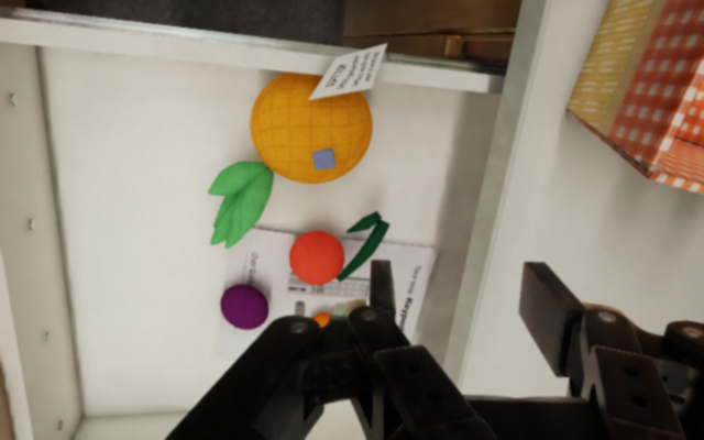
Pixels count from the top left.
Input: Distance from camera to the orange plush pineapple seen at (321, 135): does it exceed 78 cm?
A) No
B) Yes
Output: A
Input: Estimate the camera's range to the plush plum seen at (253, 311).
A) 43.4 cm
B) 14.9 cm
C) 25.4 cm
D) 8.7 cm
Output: A
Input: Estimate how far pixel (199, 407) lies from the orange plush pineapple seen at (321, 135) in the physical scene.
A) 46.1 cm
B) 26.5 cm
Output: B
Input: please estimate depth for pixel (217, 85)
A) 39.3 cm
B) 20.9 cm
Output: A
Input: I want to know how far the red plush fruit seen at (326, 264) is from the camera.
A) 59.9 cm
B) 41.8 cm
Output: B
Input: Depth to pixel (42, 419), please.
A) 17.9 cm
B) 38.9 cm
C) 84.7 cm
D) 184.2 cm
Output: B
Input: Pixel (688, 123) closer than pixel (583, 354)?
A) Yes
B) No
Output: B
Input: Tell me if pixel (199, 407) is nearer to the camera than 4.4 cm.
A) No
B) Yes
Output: A
